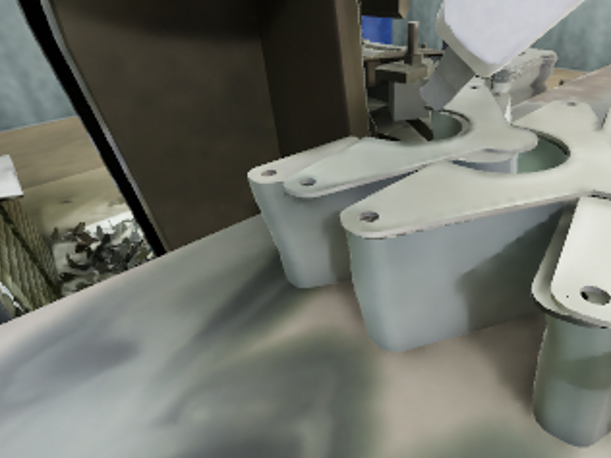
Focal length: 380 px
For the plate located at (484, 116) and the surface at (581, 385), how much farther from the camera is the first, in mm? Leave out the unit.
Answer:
108
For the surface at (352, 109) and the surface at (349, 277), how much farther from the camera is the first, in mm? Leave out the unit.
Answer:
92
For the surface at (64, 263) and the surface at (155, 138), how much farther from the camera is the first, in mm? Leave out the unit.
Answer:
1309
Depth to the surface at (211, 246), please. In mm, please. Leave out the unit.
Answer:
242
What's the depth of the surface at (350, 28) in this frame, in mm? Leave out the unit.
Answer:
264
